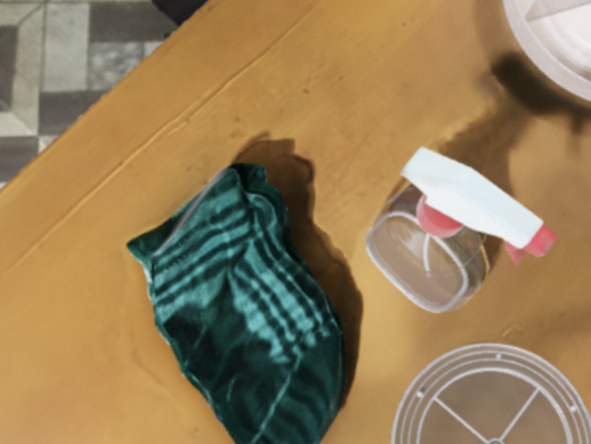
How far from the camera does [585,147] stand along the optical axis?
0.760m

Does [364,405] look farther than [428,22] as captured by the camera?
No

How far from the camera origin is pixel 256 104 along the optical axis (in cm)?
75.6

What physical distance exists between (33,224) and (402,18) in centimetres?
36.8

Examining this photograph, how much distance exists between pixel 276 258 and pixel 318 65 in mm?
197

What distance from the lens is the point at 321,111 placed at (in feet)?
2.483

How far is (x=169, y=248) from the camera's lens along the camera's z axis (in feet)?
2.285

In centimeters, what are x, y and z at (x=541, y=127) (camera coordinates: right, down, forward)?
(21.9, -8.4, 76.3)

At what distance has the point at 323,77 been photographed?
0.764 meters

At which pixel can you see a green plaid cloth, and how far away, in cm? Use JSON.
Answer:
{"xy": [199, 266], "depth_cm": 66.7}

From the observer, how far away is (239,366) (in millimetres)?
667

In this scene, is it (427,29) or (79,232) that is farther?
(427,29)

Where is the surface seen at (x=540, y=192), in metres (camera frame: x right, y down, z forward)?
(0.214, -0.026, 0.749)

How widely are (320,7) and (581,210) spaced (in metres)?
0.295

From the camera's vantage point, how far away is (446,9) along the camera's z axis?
0.786 m

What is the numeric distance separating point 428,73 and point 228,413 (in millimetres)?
342

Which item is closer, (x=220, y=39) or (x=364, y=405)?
(x=364, y=405)

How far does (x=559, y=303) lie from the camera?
2.384ft
